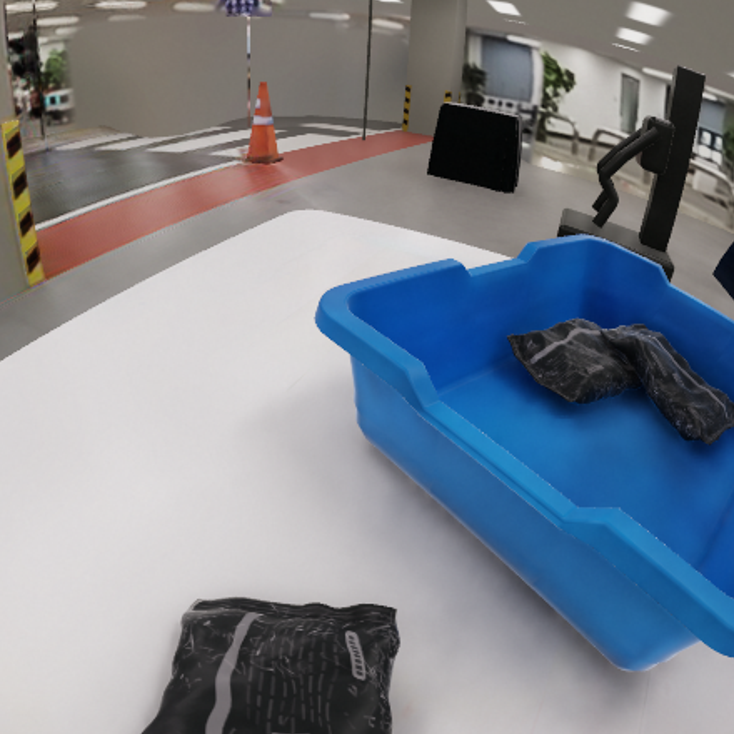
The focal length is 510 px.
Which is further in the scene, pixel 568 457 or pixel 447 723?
pixel 568 457

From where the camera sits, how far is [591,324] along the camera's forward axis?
0.381 m

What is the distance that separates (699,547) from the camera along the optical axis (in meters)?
0.234

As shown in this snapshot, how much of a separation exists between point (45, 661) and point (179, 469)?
0.117m

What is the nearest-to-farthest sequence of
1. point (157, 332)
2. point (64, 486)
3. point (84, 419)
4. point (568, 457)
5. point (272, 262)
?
point (64, 486), point (84, 419), point (568, 457), point (157, 332), point (272, 262)

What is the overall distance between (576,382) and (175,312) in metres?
0.293

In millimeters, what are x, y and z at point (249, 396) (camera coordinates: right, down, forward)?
(-70, 17, 297)

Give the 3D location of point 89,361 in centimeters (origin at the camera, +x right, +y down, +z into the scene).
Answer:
(-18.5, -0.7, 30.8)

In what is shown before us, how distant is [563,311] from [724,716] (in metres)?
0.319

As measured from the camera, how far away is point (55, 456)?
0.232m

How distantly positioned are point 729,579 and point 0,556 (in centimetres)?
31.7

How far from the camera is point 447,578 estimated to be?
0.208m

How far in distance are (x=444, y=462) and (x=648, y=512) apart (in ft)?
0.450

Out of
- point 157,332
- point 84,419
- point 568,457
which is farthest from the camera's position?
point 157,332

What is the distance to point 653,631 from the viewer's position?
0.148 meters

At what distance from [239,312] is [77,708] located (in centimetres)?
30.1

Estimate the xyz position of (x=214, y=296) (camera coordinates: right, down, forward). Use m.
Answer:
(-0.124, -0.060, 0.404)

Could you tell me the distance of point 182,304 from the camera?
15.25 inches

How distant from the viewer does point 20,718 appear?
0.392ft

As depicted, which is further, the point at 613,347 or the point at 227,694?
the point at 613,347

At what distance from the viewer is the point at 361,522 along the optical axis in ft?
0.749

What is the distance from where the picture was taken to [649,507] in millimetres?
256

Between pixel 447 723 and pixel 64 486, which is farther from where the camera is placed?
pixel 64 486
